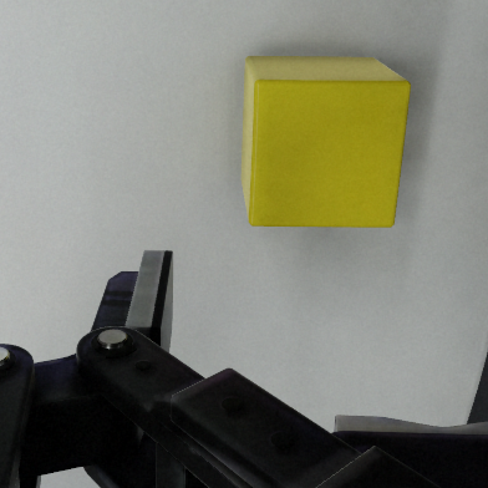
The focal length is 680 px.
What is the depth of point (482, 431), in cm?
9.8
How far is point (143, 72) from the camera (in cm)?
25.8
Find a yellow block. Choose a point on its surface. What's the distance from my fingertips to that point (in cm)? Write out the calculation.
Where the fingertips would meet: at (343, 265), depth ≈ 17.2 cm
Yellow block: at (301, 159), depth ≈ 21.8 cm
Ahead = object depth - fingertip depth = 21.8 - 17.2 = 4.6 cm
Right of the fingertips ≈ -0.4 cm
Down from the fingertips ≈ -3.0 cm
Distance = √(ahead² + right² + down²) = √(4.6² + (-0.4)² + (-3.0)²) = 5.5 cm
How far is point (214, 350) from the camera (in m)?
0.301
